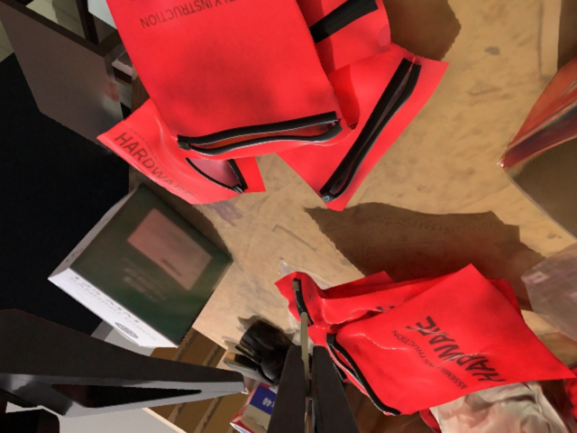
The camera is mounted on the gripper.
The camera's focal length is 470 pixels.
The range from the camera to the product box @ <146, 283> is 54.9 centimeters.
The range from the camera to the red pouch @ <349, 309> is 38.0 centimeters.
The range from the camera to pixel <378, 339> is 37.7 centimeters.
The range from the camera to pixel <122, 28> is 26.9 centimeters.
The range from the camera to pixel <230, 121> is 28.7 centimeters.
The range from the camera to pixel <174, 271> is 57.1 centimeters.
